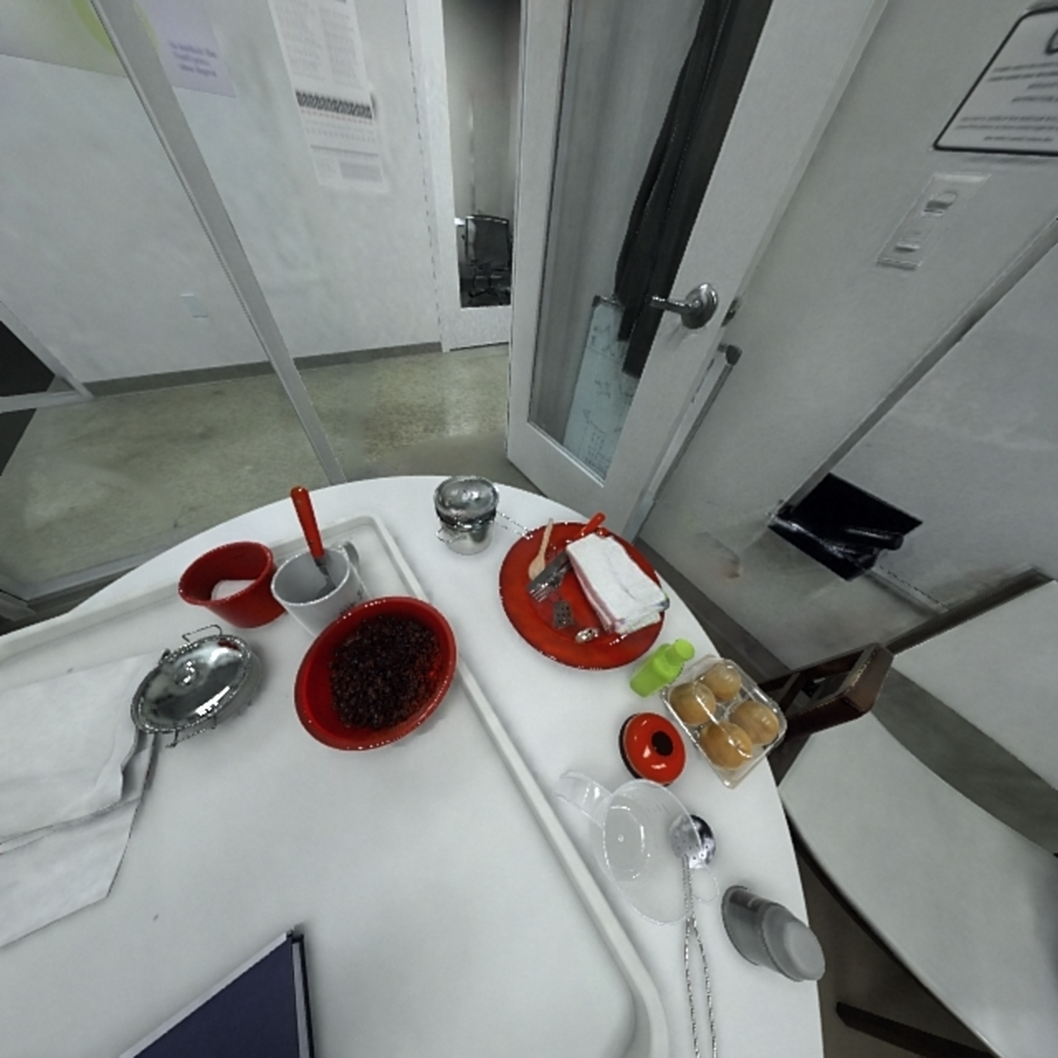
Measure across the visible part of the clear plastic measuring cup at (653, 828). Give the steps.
Actual span ≈ 8.9 cm
Edge pixels: (598, 863), (685, 808)
Span in the image = √((685 - 598)² + (863 - 808)²) = 103 px
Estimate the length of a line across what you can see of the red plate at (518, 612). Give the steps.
Actual span ≈ 23.8 cm
Edge pixels: (503, 560), (637, 659)
Span in the image = √((637 - 503)² + (659 - 560)²) = 167 px
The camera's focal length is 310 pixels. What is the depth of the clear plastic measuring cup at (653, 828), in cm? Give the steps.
Depth = focal length · actual span / span in the image = 310 · 8.9 / 103 = 26.8 cm
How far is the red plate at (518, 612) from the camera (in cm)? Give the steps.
Depth = focal length · actual span / span in the image = 310 · 23.8 / 167 = 44.2 cm
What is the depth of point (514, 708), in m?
0.380
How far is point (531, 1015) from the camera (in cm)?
23.8
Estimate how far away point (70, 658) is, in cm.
36.6
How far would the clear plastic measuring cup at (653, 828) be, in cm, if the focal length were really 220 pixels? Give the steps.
Depth = focal length · actual span / span in the image = 220 · 8.9 / 103 = 19.0 cm
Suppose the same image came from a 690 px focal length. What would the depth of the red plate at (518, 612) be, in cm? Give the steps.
Depth = focal length · actual span / span in the image = 690 · 23.8 / 167 = 98.3 cm
